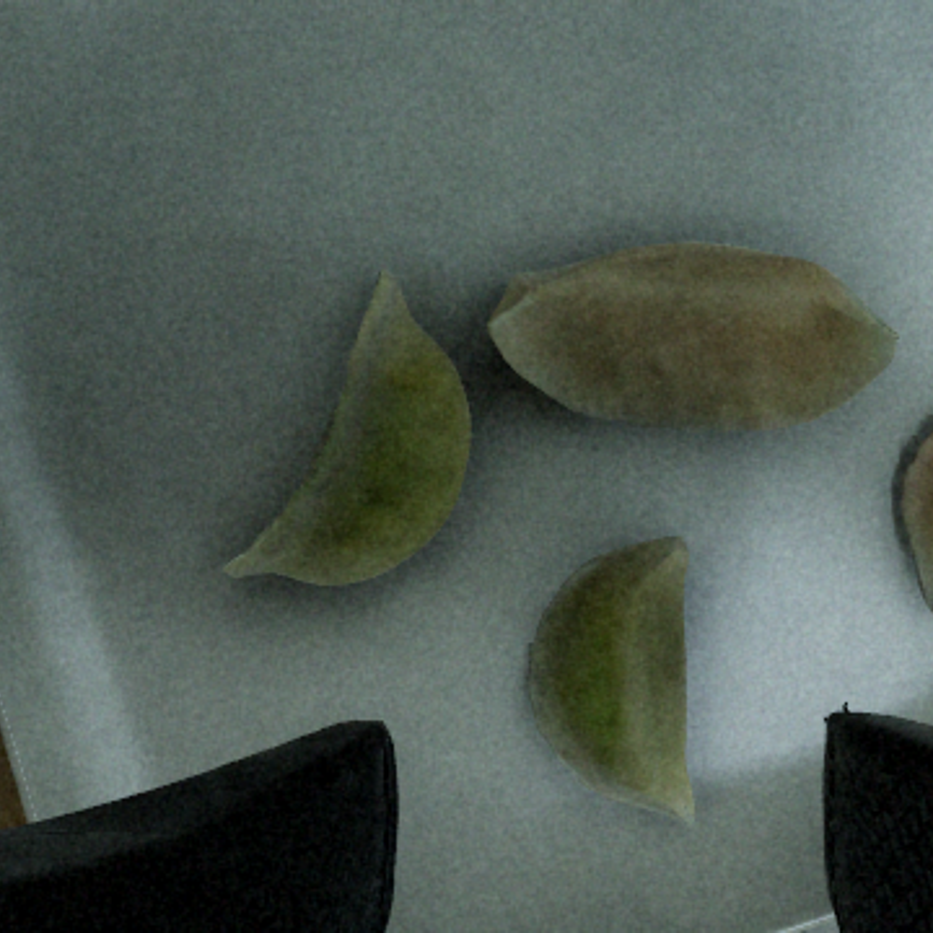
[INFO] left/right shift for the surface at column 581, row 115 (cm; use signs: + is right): -0.2
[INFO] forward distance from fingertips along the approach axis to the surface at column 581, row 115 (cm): 5.0
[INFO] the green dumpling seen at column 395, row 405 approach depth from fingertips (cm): 2.6
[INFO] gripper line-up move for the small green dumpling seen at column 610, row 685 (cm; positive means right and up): (0.2, 0.4)
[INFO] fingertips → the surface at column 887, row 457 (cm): 8.4
